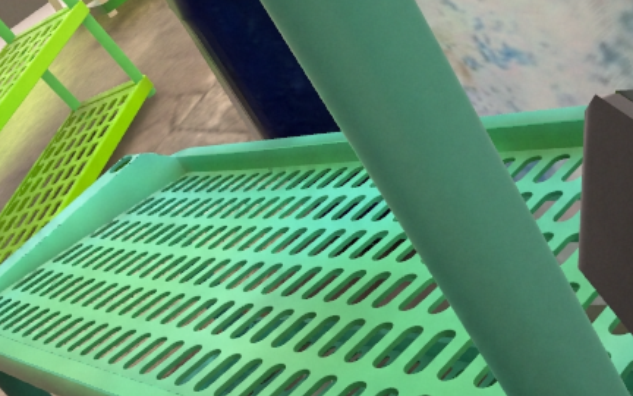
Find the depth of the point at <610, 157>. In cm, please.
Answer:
The distance from the camera to the point at <610, 157> is 7.2 cm.
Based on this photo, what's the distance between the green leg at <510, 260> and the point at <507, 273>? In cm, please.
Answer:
The 3D distance between the green leg at <510, 260> and the point at <507, 273> comes to 0.3 cm.
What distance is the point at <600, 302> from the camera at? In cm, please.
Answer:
Seen from the camera, the point at <600, 302> lies at a depth of 66.0 cm.
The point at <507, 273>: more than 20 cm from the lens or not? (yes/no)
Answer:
No
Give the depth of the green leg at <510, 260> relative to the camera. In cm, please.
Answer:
The green leg at <510, 260> is at a depth of 16.7 cm.
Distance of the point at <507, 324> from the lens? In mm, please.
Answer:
The range from the camera to the point at <507, 324> is 173 mm.
